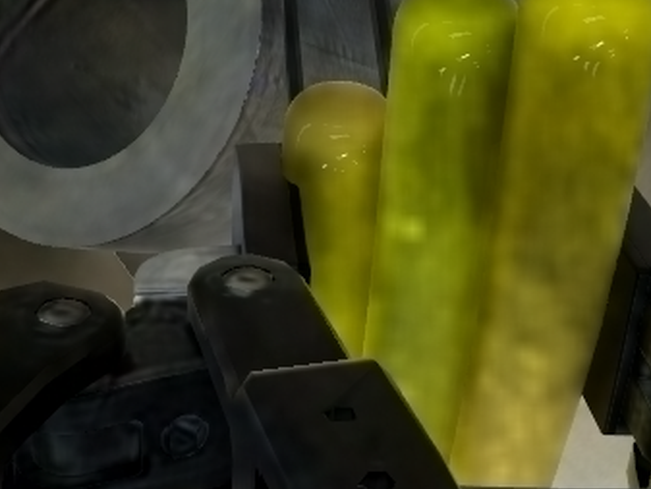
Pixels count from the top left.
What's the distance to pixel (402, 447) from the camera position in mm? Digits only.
91
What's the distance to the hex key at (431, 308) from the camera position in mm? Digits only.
146
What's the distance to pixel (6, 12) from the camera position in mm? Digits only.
312
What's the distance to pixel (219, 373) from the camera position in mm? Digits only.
109
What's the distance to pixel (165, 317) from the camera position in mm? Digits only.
126
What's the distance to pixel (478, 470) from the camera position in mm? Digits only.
161
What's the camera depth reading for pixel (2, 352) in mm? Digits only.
108
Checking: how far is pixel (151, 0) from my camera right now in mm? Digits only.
358
